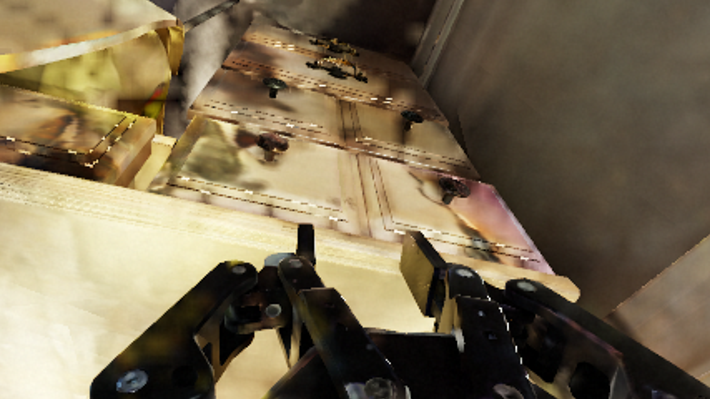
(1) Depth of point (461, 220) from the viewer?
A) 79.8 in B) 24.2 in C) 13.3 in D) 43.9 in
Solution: C) 13.3 in
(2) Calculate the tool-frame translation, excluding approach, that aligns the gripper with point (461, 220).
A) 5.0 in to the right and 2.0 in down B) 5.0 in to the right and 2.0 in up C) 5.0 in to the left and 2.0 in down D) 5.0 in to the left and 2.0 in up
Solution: A) 5.0 in to the right and 2.0 in down
